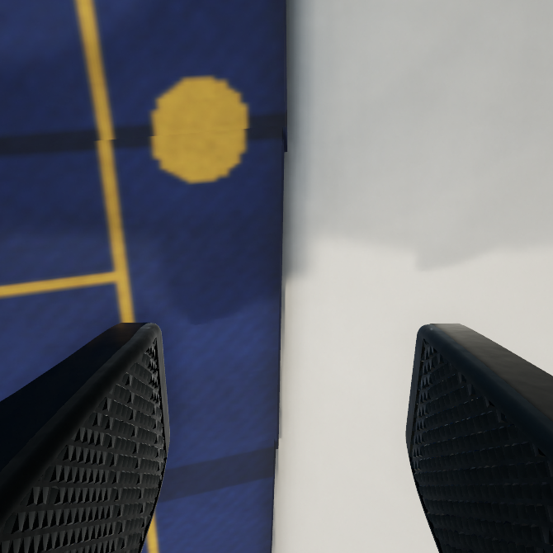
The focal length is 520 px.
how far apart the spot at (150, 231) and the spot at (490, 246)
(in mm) 75mm.
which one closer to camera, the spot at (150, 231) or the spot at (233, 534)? The spot at (150, 231).
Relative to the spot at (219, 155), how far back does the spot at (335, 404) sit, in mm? 40mm.
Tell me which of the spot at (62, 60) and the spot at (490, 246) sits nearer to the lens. The spot at (62, 60).
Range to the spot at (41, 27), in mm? 71mm.
